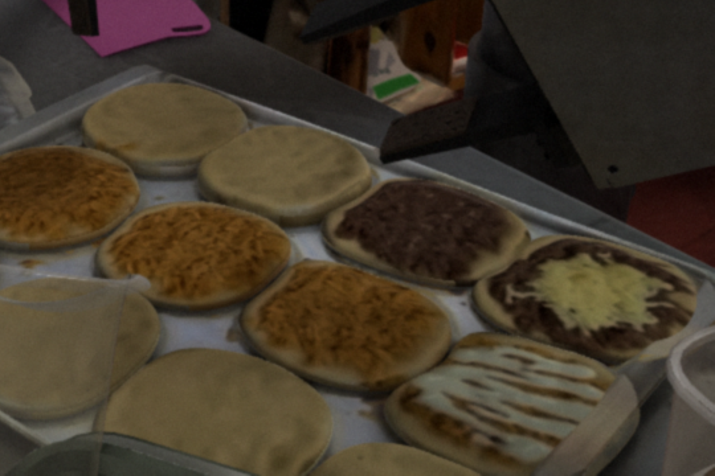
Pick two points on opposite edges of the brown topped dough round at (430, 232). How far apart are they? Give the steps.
True size ~ 10.3 cm
Edges: (343, 206), (516, 258)
Size in pixels = sqrt((516 - 343)**2 + (258 - 206)**2) = 181 px
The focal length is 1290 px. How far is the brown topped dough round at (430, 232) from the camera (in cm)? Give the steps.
Depth = focal length * true size / size in pixels = 1290 * 10.3 / 181 = 73.4 cm
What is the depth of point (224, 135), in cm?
79.4
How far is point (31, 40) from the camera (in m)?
0.947
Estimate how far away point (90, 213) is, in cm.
71.5
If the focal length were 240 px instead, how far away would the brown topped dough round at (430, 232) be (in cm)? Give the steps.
Depth = focal length * true size / size in pixels = 240 * 10.3 / 181 = 13.7 cm
